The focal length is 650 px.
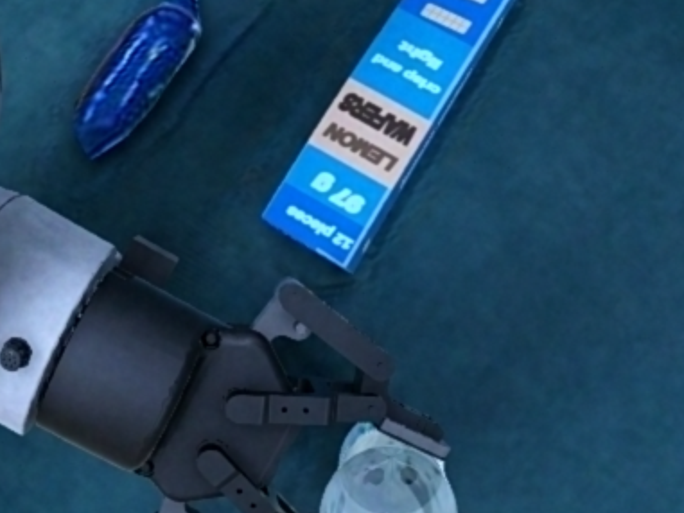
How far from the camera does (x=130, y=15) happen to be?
41.1 cm

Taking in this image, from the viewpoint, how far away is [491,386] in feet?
1.222

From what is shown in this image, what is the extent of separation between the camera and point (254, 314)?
15.26 inches

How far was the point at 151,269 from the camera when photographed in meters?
0.309

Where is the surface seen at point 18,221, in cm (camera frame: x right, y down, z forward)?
(-12.2, -1.4, 22.4)

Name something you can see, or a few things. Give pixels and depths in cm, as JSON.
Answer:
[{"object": "blue snack packet", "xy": [133, 81], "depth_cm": 37.9}]

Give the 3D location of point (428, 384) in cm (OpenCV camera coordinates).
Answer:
(5.1, 7.6, 37.6)

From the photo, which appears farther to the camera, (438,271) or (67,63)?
(67,63)

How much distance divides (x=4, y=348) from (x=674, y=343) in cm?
36.2

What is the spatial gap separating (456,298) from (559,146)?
0.374ft

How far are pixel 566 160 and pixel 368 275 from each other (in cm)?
14.0

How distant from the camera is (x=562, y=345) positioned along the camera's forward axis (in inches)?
14.59

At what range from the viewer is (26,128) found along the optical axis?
41.1 centimetres

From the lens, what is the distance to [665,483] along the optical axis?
358 mm

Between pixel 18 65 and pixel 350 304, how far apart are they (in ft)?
0.962

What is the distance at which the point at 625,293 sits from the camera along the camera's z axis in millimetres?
369
